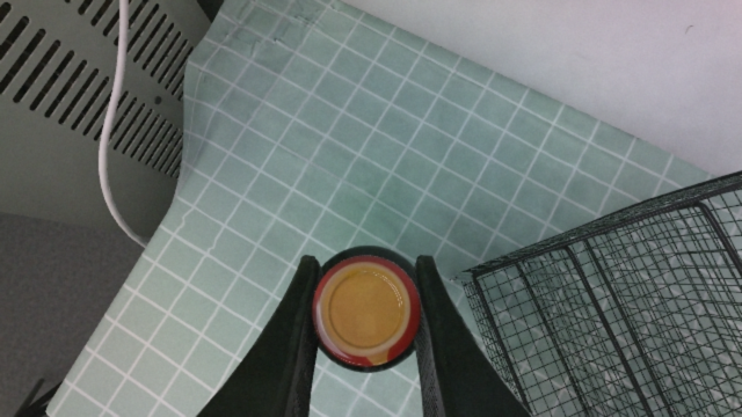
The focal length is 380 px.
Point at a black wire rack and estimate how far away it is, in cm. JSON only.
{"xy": [682, 204], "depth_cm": 25.4}
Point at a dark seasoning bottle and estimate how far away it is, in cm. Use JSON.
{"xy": [362, 309], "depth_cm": 10.9}
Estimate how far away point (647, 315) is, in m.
0.418
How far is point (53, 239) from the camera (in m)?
1.219
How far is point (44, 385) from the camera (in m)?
1.138
